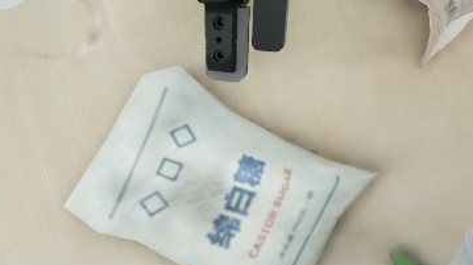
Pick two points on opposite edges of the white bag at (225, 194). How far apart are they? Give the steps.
True span ≈ 17.9 cm
Edge pixels: (113, 125), (320, 253)
Span in the image = √((320 − 113)² + (253 − 125)²) = 243 px
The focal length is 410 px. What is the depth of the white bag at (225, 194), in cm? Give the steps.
Depth = focal length × true span ÷ span in the image = 410 × 17.9 ÷ 243 = 30.2 cm
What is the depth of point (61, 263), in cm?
32.8
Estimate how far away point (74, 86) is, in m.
0.350
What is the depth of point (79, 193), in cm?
30.7
